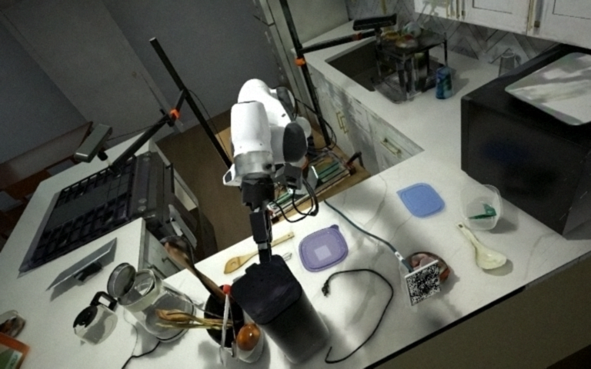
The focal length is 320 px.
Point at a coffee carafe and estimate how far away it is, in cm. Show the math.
Location: (97, 320)
Edge pixels: (84, 309), (112, 330)
Size in the image = √((112 − 84)² + (330 − 309)²) = 35 px
Real size ≈ 13.5 cm
Distance from the camera = focal length × real size ÷ size in the image = 320 × 13.5 ÷ 35 = 123.4 cm
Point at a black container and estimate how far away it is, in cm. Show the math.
Location: (269, 290)
Edge pixels: (260, 327), (303, 291)
Size in the image = √((303 − 260)² + (327 − 291)²) = 56 px
Real size ≈ 12.8 cm
Distance from the camera = focal length × real size ÷ size in the image = 320 × 12.8 ÷ 56 = 73.1 cm
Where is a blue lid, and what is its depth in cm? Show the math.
Location: (422, 194)
Edge pixels: (407, 209), (434, 190)
Size in the image = √((434 − 407)² + (209 − 190)²) = 33 px
Real size ≈ 12.4 cm
Distance from the camera = focal length × real size ÷ size in the image = 320 × 12.4 ÷ 33 = 120.2 cm
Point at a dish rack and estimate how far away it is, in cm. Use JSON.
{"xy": [403, 84], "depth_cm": 166.9}
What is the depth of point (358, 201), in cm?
126.9
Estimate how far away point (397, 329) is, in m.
0.877
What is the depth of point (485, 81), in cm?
156.4
